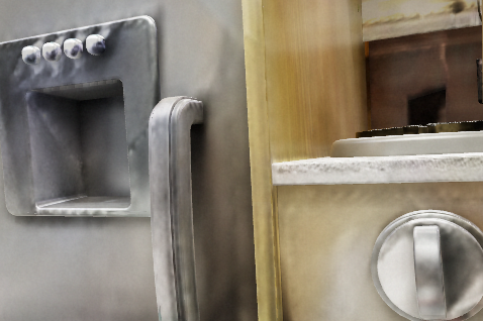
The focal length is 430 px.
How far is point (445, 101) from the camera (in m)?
0.55
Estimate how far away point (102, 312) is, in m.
0.29
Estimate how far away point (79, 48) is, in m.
0.27
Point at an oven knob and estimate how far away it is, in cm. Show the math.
Position in the image: (432, 269)
Opposite edges: (431, 218), (431, 320)
Size in pixels = 320 − 218 = 102 px
Real size ≈ 4.6 cm
Depth = focal length × real size / size in pixels = 430 × 4.6 / 102 = 19.4 cm
